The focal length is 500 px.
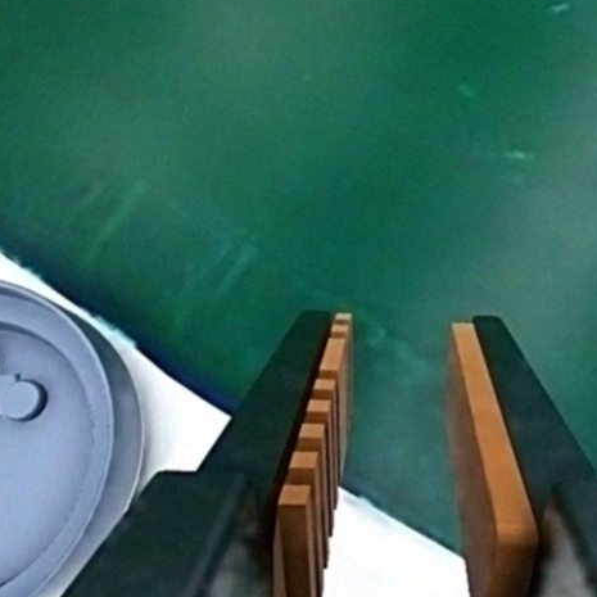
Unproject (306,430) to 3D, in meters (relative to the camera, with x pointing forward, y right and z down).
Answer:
(0.044, 0.002, 0.012)

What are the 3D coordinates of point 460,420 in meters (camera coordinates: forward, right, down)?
(0.053, 0.019, 0.014)

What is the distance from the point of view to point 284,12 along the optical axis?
142mm

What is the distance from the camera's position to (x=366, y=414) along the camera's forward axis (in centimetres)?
10.1

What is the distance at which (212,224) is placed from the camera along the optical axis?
0.12 m

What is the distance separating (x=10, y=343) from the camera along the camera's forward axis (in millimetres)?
114

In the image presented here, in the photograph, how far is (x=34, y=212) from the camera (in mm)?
131

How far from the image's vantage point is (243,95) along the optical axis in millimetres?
134

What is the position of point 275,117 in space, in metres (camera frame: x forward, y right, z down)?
(0.131, -0.002, -0.042)

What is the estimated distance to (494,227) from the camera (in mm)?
110

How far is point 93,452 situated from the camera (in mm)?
98

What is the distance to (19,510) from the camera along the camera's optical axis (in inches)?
4.00
